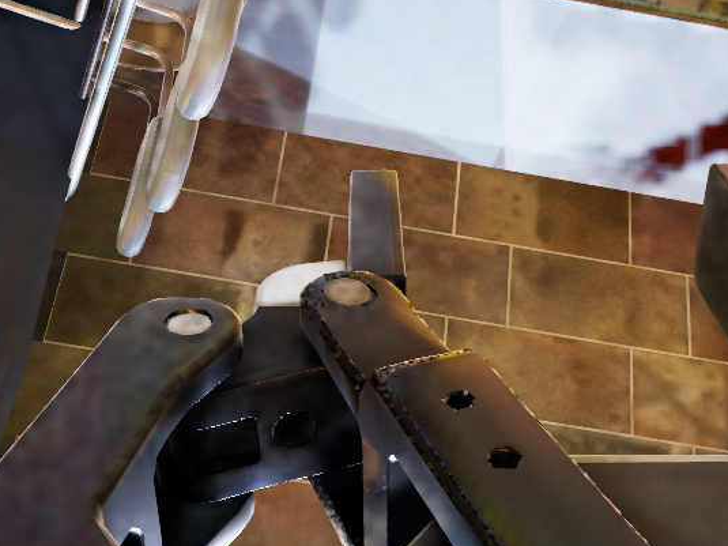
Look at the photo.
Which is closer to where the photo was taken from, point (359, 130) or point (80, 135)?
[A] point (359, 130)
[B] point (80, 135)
B
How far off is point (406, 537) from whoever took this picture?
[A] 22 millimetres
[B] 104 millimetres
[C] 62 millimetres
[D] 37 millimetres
B
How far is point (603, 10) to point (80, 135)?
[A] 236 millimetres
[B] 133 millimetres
A
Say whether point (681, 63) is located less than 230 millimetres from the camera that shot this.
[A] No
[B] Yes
A
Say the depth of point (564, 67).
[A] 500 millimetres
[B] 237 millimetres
A
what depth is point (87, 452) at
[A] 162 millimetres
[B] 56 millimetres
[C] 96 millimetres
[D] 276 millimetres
C
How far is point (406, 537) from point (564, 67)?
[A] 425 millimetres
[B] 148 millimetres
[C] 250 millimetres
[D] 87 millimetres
A
